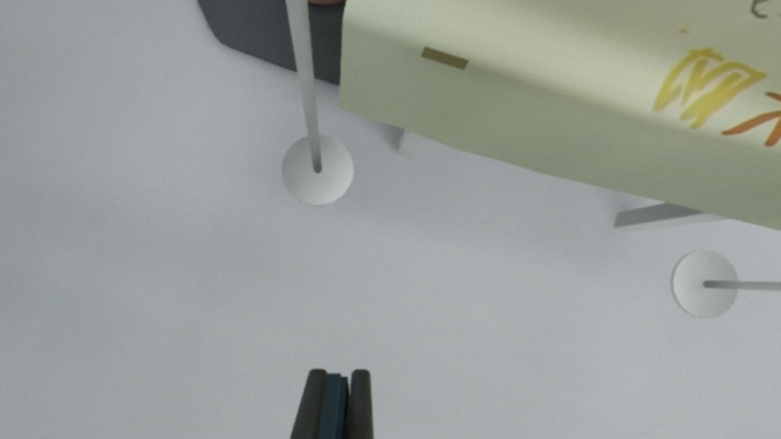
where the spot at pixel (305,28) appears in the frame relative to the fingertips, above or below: above
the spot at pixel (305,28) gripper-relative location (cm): left by 5.7, up by 3.0, forward by 41.6
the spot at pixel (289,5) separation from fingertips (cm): 38.4
